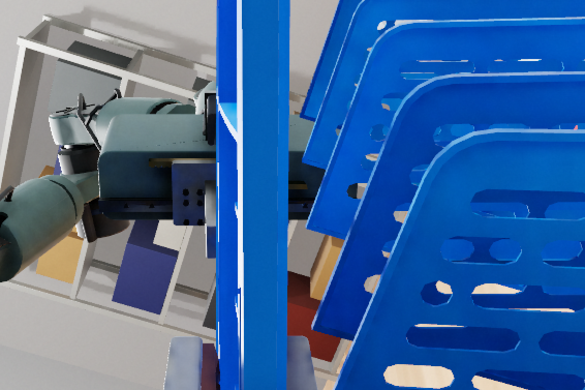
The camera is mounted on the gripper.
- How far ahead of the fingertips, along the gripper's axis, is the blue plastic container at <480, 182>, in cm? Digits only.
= 5.2
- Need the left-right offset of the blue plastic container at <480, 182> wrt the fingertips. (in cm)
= right 5.3
